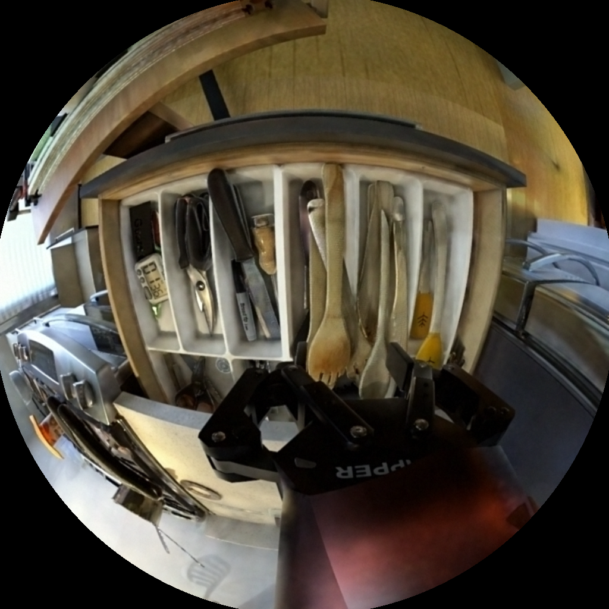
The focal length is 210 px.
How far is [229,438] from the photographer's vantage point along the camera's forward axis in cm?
6.3

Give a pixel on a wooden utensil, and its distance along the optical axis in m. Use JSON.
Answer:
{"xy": [331, 349], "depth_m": 0.281}

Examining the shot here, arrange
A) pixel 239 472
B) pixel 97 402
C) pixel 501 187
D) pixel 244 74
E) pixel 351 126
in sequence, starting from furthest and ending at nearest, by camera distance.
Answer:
pixel 244 74 → pixel 97 402 → pixel 501 187 → pixel 351 126 → pixel 239 472

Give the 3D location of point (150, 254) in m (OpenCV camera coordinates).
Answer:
(-0.269, -0.086, 0.300)

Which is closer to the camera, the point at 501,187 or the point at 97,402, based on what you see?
the point at 501,187

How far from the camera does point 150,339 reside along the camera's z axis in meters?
0.34

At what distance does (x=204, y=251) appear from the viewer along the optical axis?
0.30 m

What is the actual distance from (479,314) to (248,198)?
403mm

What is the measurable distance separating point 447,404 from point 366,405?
68 millimetres

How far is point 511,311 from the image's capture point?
9.33 inches

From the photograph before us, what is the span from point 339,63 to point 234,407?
1512mm

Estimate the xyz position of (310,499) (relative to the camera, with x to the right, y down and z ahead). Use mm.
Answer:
(1, 44, 34)

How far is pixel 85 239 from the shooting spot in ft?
2.91

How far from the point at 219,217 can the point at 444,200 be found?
34.2cm

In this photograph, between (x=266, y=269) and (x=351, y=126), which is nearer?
(x=351, y=126)

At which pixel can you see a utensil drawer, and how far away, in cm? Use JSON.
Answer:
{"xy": [347, 135], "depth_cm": 16.4}

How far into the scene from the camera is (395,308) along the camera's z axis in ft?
0.96

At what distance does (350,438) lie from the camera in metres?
0.06

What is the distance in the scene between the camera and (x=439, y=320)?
29.4 centimetres

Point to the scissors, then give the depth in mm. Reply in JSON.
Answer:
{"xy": [188, 239], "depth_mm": 276}

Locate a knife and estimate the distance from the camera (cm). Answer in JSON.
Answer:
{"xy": [241, 245], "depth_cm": 26.9}
